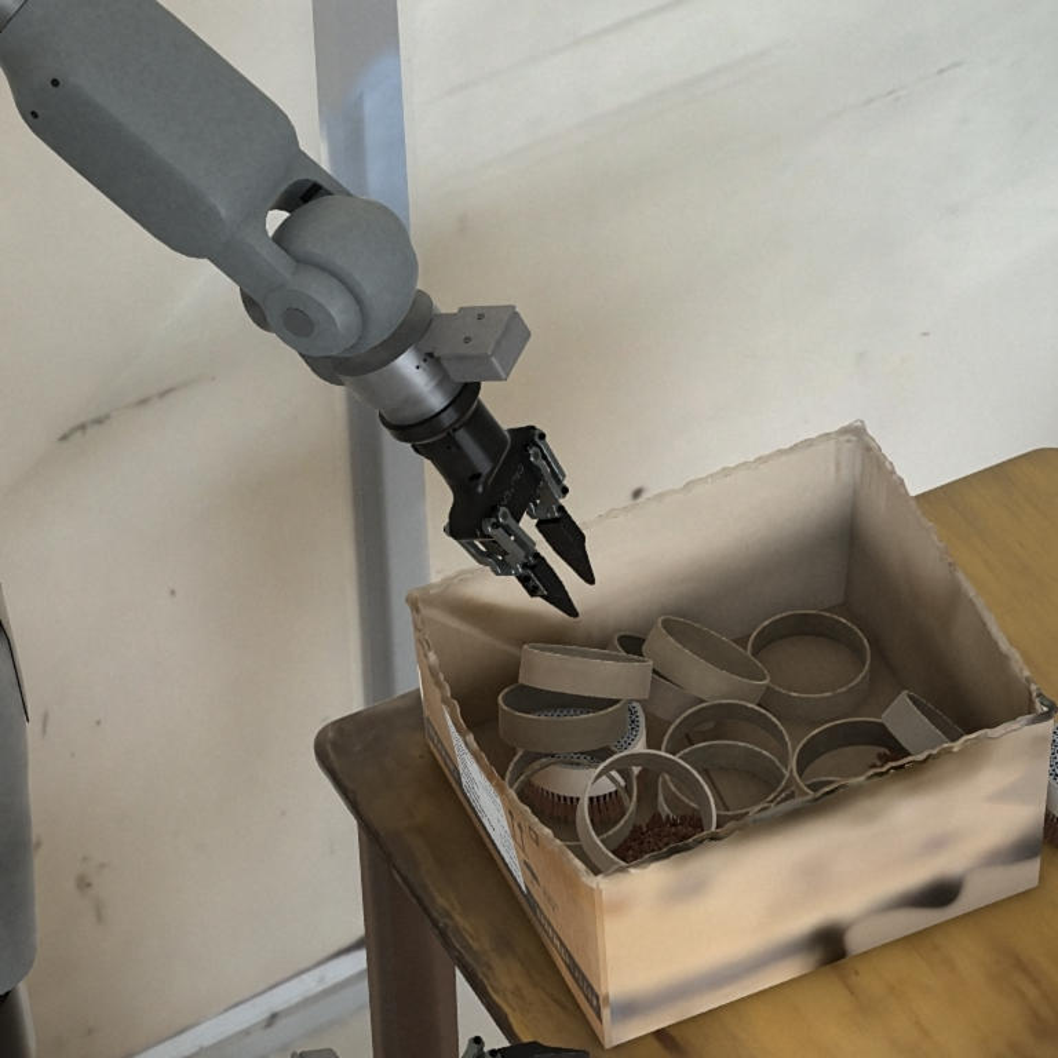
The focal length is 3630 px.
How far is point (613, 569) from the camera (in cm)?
253.8
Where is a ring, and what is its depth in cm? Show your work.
Pixel: (586, 666)
Endpoints: (521, 663), (650, 679)
Span in the image = √((650 − 521)² + (679 − 663)²) = 130 px
Real span ≈ 8.9 cm
Distance from the camera = focal length × real span ÷ span in the image = 3630 × 8.9 ÷ 130 = 248.5 cm
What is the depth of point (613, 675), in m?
2.454
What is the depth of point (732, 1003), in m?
2.405
